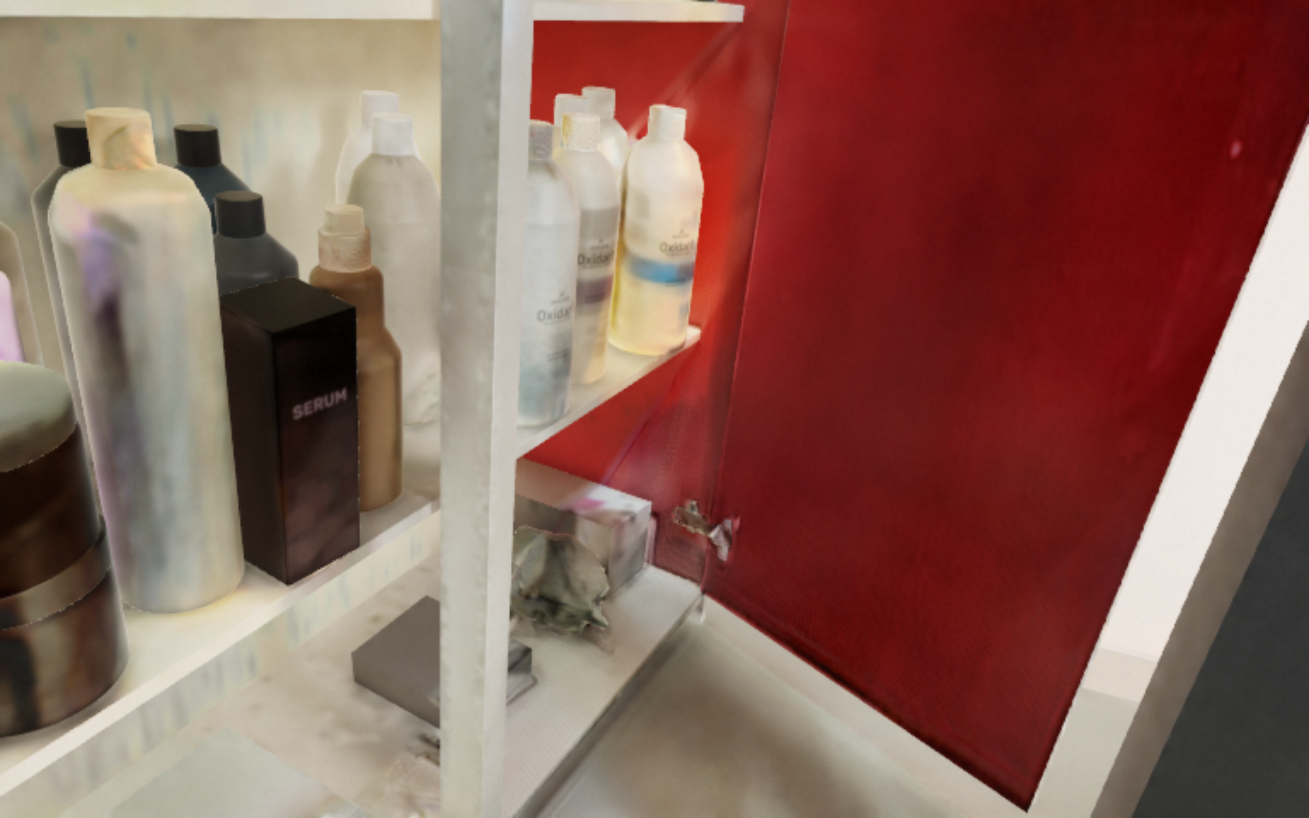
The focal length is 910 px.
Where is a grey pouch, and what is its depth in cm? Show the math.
Location: (563, 587)
Edge pixels: (558, 625), (561, 535)
Size in the image = √((561 - 558)² + (625 - 535)²) = 90 px
Physical size ≈ 11.2 cm
Distance = focal length · physical size / size in the image = 910 · 11.2 / 90 = 113.2 cm
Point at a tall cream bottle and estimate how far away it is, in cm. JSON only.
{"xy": [125, 239], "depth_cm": 46.2}
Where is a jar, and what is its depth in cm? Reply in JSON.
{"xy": [80, 665], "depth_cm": 48.2}
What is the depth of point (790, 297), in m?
1.001
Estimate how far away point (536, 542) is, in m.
1.099
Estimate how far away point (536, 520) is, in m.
1.200
